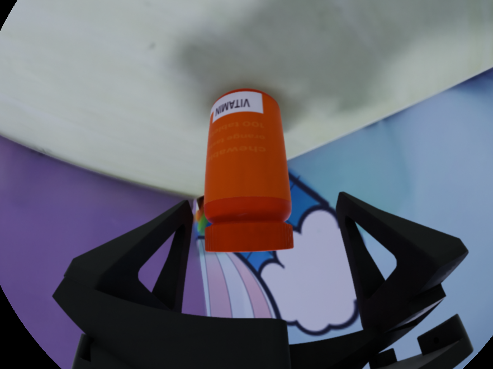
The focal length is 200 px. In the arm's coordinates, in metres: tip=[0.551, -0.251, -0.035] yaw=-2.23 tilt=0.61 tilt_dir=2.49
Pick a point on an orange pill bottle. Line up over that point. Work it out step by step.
Orange pill bottle: at (255, 143)
Where the gripper would land: (260, 143)
Gap right in the picture ≈ -0.003 m
Gap up in the picture ≈ 0.020 m
Picture right, in the arm's axes = (cos(yaw), sin(yaw)) = (cos(-2.23), sin(-2.23)) = (-0.612, -0.790)
Picture up, in the arm's axes = (-sin(yaw), cos(yaw)) = (0.790, -0.612)
Move = gap right × picture right + gap up × picture up = -0.003 × (-0.612, -0.790) + 0.020 × (0.790, -0.612) = (0.018, -0.010) m
Target = tip + move = (0.551, -0.251) + (0.018, -0.010) = (0.569, -0.261) m
Length of the move = √(0.018² + (-0.010)²) = 0.021 m
Lined up before moving (within 0.02 m)? 0.021 ≥ 0.02, so no
